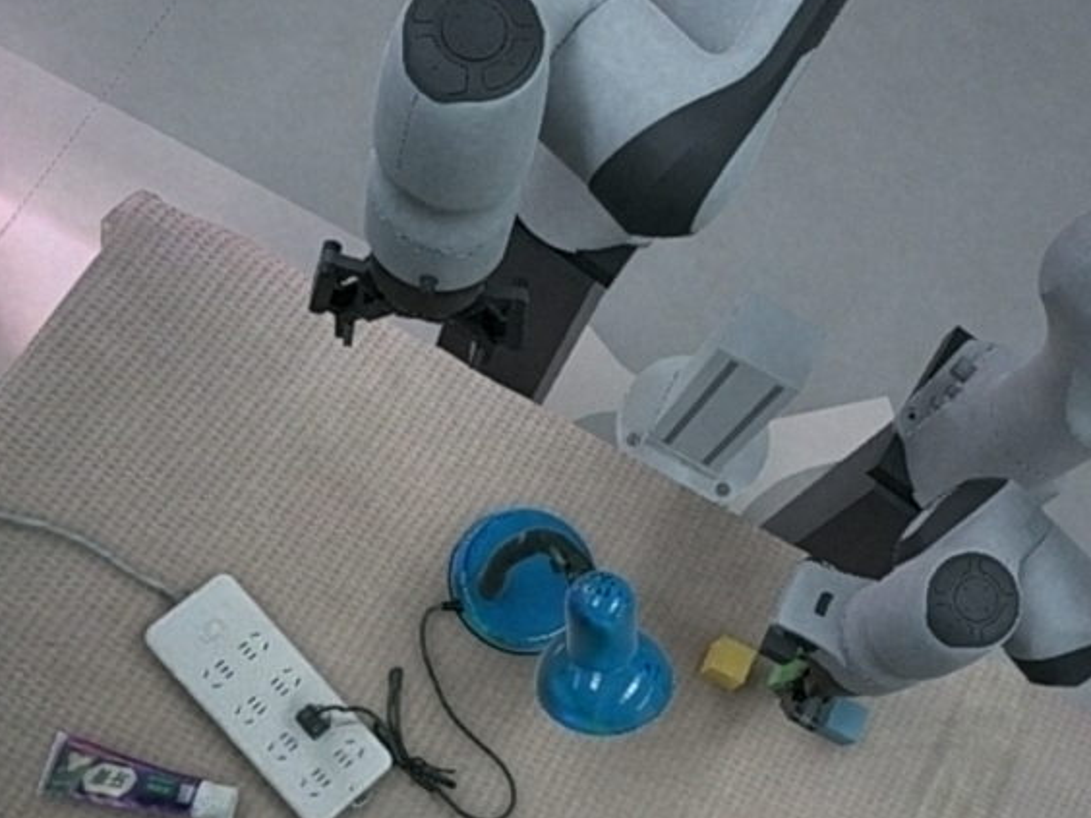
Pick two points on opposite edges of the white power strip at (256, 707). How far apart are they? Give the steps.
True size ≈ 9.0 cm
Edges: (227, 734), (307, 662)
Size in pixels = sqrt((307 - 227)^2 + (734 - 662)^2) = 108 px
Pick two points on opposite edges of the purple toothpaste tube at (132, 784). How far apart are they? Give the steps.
True size ≈ 13.0 cm
Edges: (46, 763), (194, 800)
Size in pixels = sqrt((194 - 46)^2 + (800 - 763)^2) = 153 px
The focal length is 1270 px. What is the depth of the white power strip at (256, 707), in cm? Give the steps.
Distance = focal length * true size / size in pixels = 1270 * 9.0 / 108 = 105.8 cm
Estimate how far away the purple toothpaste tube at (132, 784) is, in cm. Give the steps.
Distance = focal length * true size / size in pixels = 1270 * 13.0 / 153 = 107.9 cm
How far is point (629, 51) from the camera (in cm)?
66.7
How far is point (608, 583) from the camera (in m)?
0.95
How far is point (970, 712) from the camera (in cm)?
129.2
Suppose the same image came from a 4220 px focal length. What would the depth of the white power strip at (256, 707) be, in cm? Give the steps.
Distance = focal length * true size / size in pixels = 4220 * 9.0 / 108 = 351.7 cm
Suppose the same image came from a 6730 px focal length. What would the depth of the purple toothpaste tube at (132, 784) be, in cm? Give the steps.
Distance = focal length * true size / size in pixels = 6730 * 13.0 / 153 = 571.8 cm
